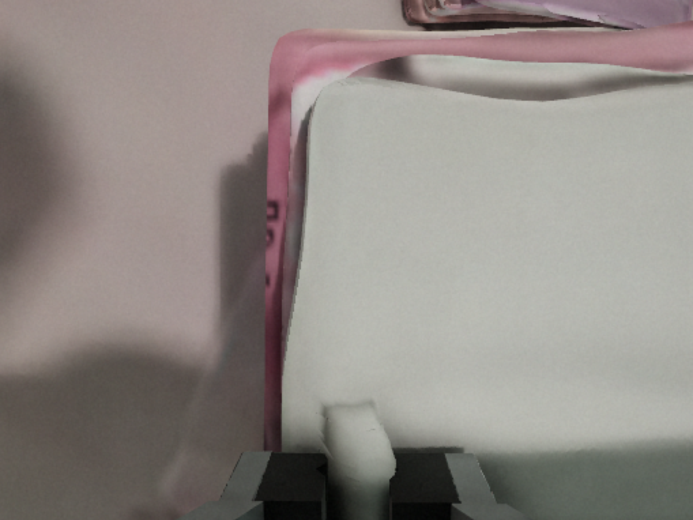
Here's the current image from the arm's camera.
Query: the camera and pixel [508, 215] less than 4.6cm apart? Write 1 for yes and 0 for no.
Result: 0
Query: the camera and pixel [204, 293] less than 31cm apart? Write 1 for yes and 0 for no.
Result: 1
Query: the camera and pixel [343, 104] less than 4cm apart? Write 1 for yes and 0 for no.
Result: 0
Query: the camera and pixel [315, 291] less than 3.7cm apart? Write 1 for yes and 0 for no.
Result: 0
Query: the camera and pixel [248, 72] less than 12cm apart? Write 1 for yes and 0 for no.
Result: 0
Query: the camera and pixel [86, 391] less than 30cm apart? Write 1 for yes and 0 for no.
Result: 1
